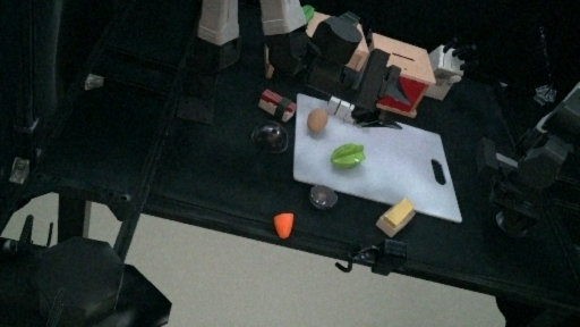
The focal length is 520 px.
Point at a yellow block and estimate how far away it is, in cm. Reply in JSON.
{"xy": [401, 211], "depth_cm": 96.7}
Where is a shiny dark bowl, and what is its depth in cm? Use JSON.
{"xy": [274, 136], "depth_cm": 100.6}
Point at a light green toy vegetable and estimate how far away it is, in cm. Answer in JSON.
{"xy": [346, 157], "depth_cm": 101.9}
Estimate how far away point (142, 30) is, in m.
1.17
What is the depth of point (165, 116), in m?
0.98
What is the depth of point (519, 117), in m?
1.45
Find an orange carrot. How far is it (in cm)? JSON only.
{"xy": [280, 221], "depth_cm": 86.9}
